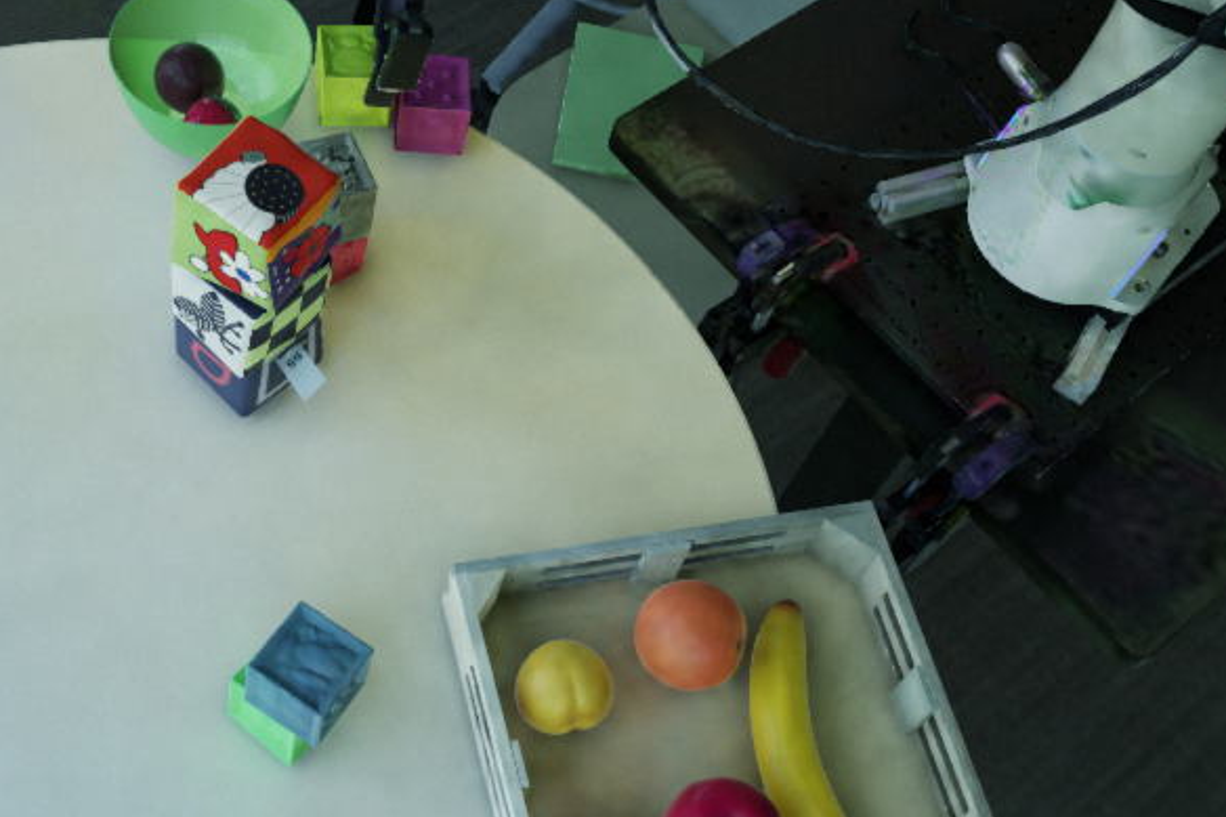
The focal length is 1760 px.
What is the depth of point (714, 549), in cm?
120.2
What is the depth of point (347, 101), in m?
1.372
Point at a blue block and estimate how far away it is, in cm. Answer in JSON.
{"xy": [311, 662], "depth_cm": 104.1}
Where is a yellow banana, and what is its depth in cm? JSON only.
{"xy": [792, 736], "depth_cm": 112.3}
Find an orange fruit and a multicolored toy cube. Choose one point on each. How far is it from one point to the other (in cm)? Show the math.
Orange fruit: pixel (681, 639), depth ≈ 112.3 cm
Multicolored toy cube: pixel (219, 232), depth ≈ 104.9 cm
Difference across the image ≈ 38.1 cm
Depth difference = 112.3 - 104.9 = 7.4 cm
Total distance = sqrt(difference across the image^2 + depth difference^2) = sqrt(38.1^2 + 7.4^2) = 38.8 cm
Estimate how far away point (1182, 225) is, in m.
1.417
